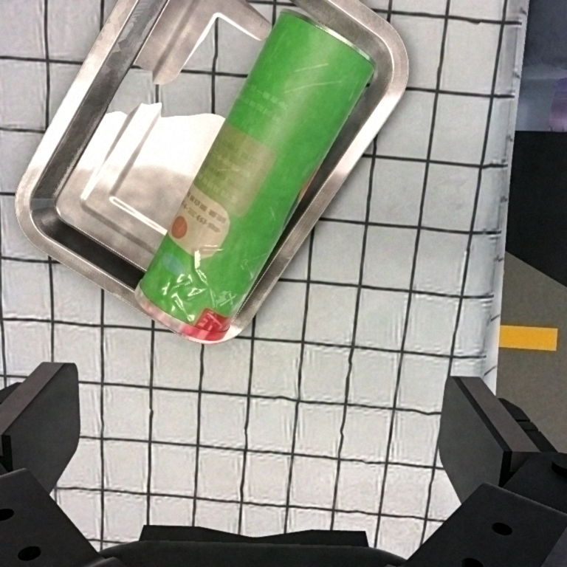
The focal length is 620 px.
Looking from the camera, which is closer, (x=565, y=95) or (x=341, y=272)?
(x=341, y=272)

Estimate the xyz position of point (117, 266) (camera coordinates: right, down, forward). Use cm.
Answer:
(-11.9, -1.2, 44.5)

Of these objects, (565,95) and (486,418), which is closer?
(486,418)

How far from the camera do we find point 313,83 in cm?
35.6

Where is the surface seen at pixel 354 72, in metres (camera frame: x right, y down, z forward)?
(0.041, -0.123, 0.362)

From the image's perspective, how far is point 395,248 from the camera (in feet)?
1.461

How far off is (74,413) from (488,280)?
0.368 meters

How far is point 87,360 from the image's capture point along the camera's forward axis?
47.2 cm

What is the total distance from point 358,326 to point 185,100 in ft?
0.665

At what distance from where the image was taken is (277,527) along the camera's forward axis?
50.8 centimetres

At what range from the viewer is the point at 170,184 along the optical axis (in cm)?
43.8

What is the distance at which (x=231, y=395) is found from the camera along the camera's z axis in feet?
1.567

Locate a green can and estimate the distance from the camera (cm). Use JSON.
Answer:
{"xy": [281, 83], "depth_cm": 35.8}

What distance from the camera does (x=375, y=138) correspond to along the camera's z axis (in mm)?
427

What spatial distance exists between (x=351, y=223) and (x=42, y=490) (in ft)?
1.233

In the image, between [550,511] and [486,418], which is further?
[486,418]

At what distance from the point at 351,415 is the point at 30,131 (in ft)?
1.025

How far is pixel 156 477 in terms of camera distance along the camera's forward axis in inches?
19.60
